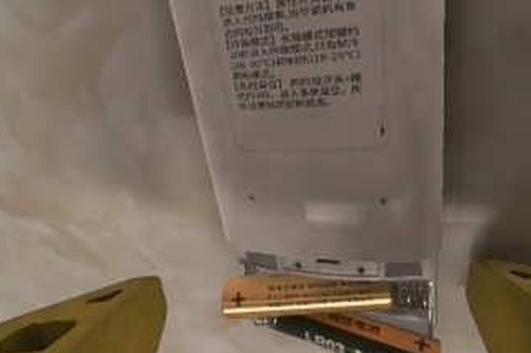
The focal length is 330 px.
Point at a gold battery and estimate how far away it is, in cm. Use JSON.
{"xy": [370, 294], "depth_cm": 8.1}
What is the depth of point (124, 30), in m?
0.089
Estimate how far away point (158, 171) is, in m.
0.103
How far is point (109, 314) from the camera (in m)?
0.064
